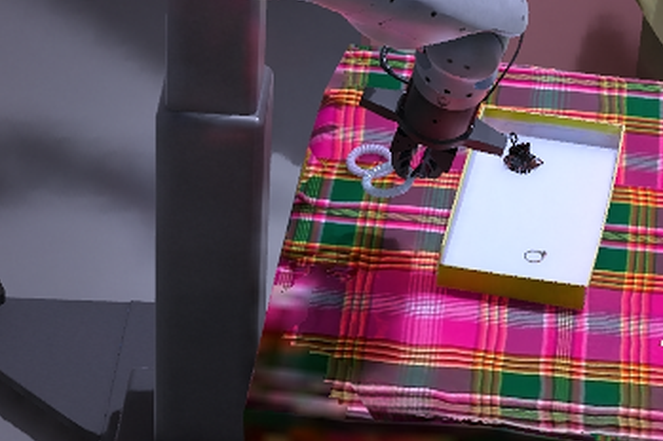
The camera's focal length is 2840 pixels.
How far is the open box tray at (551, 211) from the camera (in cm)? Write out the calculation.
Actual size: about 15.7 cm
Edge pixels: (458, 189), (605, 222)
Apparent size = sqrt((605 - 458)^2 + (222 - 189)^2) = 151 px
Depth = focal length * actual size / apparent size = 2840 * 15.7 / 151 = 295.3 cm
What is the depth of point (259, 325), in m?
3.24
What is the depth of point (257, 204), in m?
3.12
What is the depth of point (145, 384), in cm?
345.6
